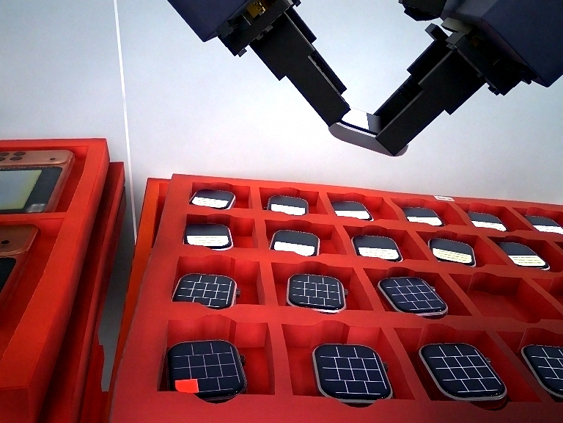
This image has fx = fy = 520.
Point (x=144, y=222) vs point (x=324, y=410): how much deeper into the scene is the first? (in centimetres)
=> 23.3
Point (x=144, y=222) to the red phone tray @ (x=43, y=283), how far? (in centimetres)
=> 19.4
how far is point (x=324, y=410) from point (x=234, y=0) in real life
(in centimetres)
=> 19.8
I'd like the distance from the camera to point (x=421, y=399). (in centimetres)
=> 27.2
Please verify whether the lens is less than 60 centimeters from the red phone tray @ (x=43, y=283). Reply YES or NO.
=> YES
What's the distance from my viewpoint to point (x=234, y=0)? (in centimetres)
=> 23.5
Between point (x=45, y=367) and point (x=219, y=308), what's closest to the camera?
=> point (x=45, y=367)
